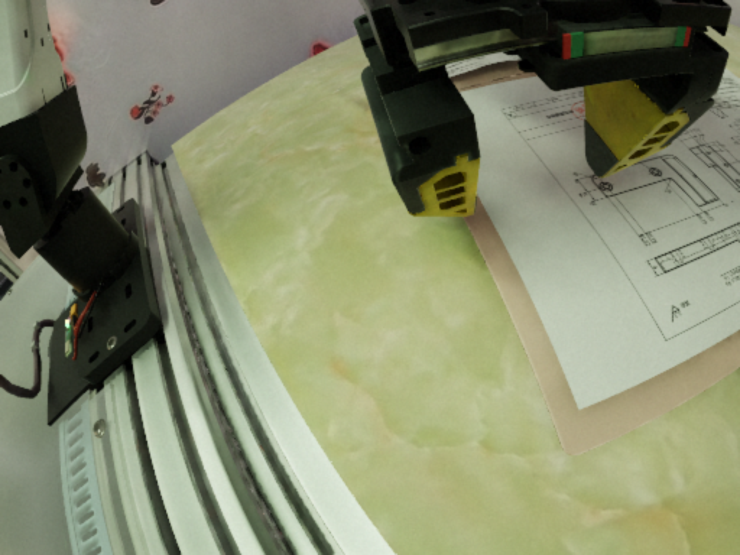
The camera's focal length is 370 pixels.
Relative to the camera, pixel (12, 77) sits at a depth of 11.0 centimeters.
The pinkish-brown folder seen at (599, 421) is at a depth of 9.9 centimeters.
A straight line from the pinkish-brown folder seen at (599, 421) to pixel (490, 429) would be 3.7 centimeters long.
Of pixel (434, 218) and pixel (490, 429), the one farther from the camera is pixel (434, 218).
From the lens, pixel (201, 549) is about 11.1 centimeters away.
